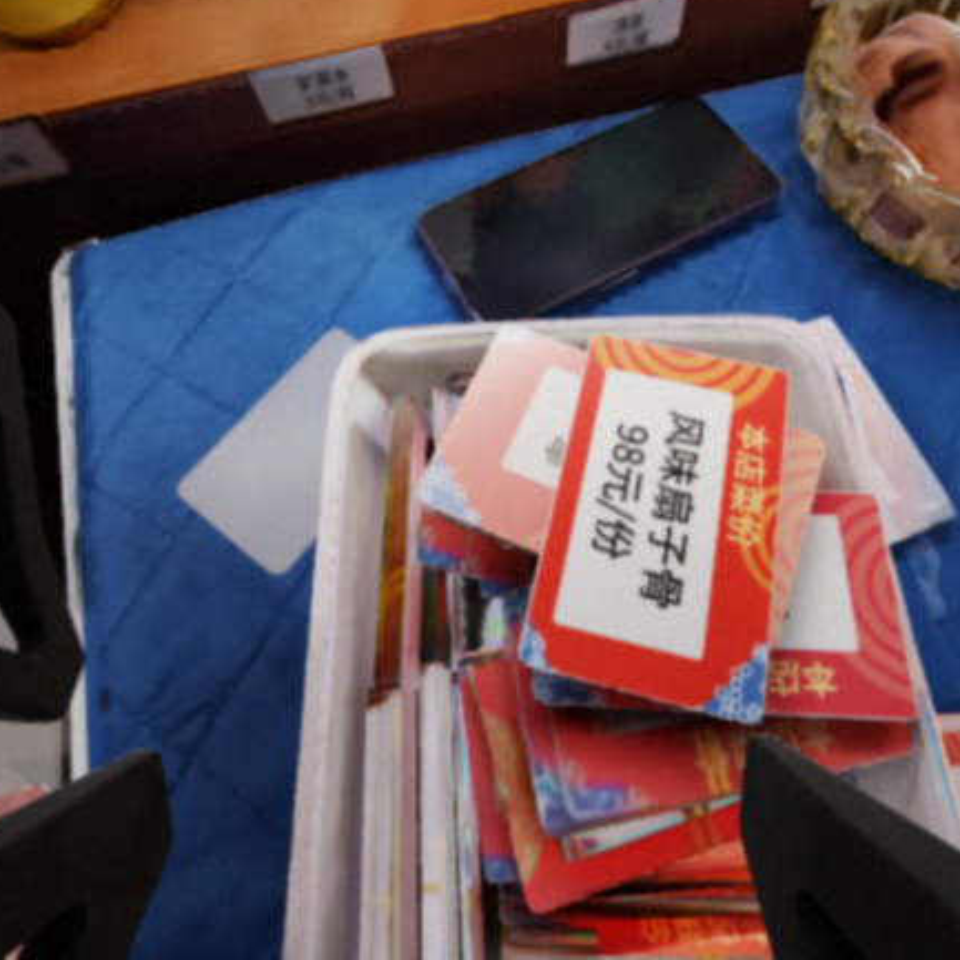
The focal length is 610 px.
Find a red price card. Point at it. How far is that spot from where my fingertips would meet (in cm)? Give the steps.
Where the fingertips would meet: pixel (451, 788), depth: about 7.5 cm
Red price card: pixel (677, 517), depth: about 14.8 cm
Ahead = object depth - fingertip depth = 14.8 - 7.5 = 7.3 cm
Right of the fingertips: about 4.7 cm
Down from the fingertips: about -2.3 cm
Straight-line distance = sqrt(ahead^2 + right^2 + down^2) = sqrt(7.3^2 + 4.7^2 + (-2.3)^2) = 9.0 cm
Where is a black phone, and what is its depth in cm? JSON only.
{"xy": [559, 264], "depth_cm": 27.5}
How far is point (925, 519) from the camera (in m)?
0.228
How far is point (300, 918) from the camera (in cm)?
13.1
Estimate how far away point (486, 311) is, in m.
0.266
